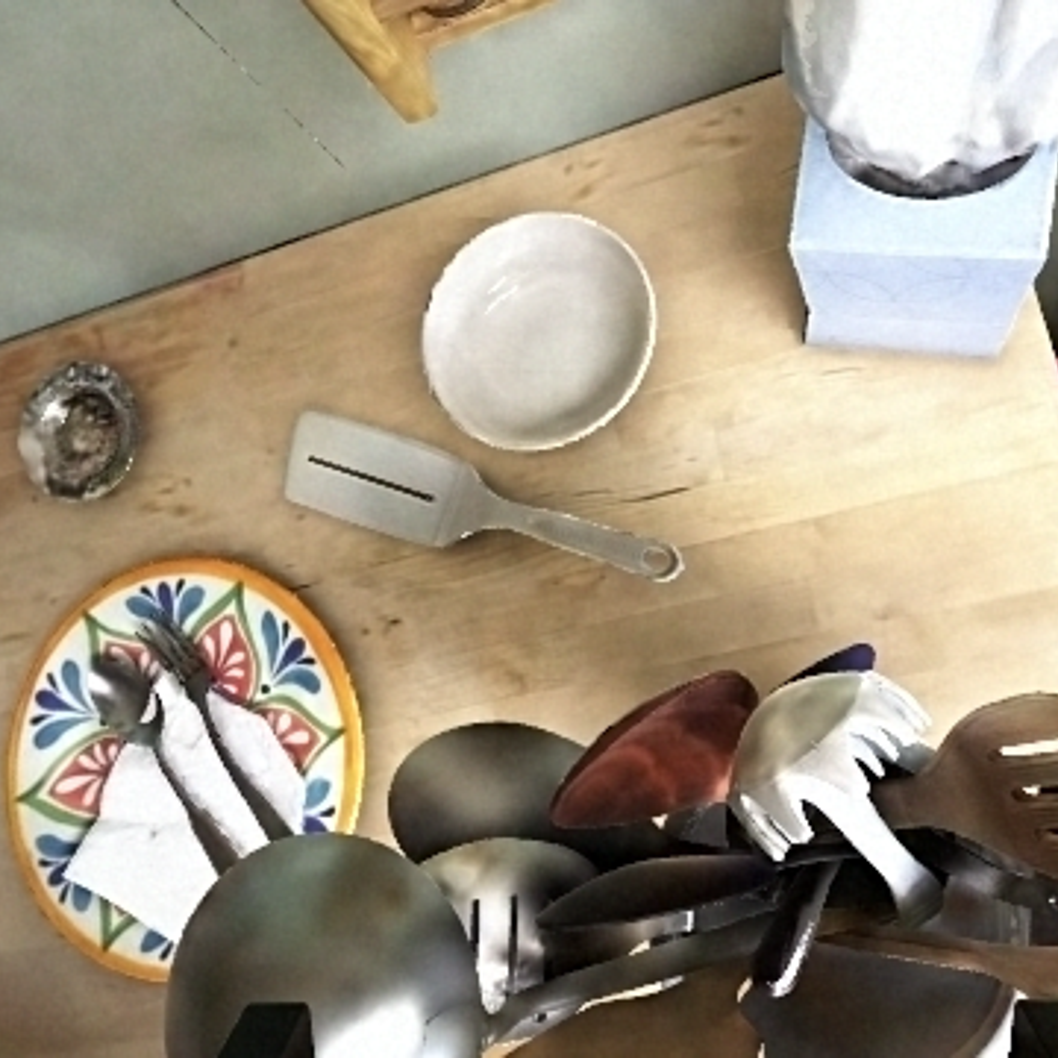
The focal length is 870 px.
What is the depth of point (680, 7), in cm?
48.2
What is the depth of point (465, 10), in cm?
36.4
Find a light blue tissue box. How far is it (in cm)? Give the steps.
Pixel: (936, 274)
Opposite edges: (790, 229), (1045, 253)
Apparent size = √((1045 − 790)² + (253 − 229)²) = 256 px
Actual size ≈ 10.8 cm
Distance = focal length × actual size / apparent size = 870 × 10.8 / 256 = 36.7 cm
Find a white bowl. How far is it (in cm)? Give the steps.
Pixel: (530, 318)
Opposite edges: (537, 211), (537, 449)
Apparent size = 449 − 211 = 238 px
Actual size ≈ 14.2 cm
Distance = focal length × actual size / apparent size = 870 × 14.2 / 238 = 51.9 cm
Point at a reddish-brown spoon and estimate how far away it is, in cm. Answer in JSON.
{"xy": [665, 753], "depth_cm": 25.7}
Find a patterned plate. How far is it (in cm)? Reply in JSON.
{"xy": [74, 750], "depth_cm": 59.4}
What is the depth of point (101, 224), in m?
0.560
